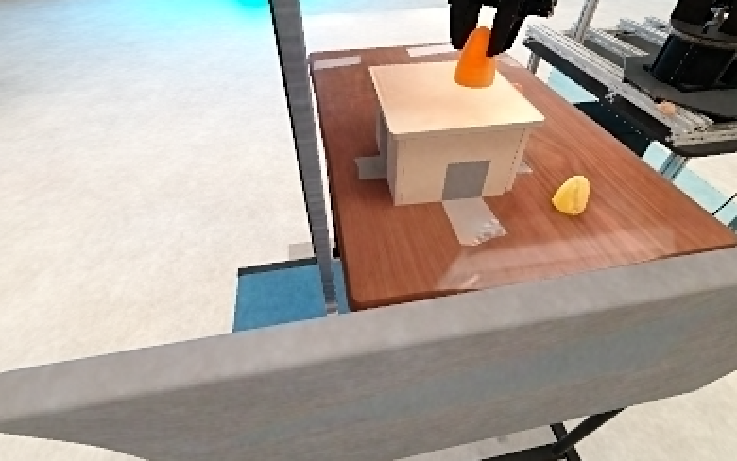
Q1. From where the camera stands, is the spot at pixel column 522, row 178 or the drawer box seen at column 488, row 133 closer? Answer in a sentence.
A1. The drawer box seen at column 488, row 133 is closer to the camera.

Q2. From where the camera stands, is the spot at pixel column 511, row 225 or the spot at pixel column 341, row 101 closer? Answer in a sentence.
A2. The spot at pixel column 511, row 225 is closer to the camera.

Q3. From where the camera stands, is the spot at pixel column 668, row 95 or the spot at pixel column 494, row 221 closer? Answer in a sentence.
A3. The spot at pixel column 494, row 221 is closer to the camera.

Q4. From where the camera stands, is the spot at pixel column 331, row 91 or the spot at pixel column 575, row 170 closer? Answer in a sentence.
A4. The spot at pixel column 575, row 170 is closer to the camera.

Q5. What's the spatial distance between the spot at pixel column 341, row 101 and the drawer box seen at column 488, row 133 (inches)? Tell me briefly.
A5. 11.2 inches

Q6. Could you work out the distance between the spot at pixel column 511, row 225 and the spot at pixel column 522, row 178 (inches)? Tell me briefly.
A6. Roughly 3.2 inches.

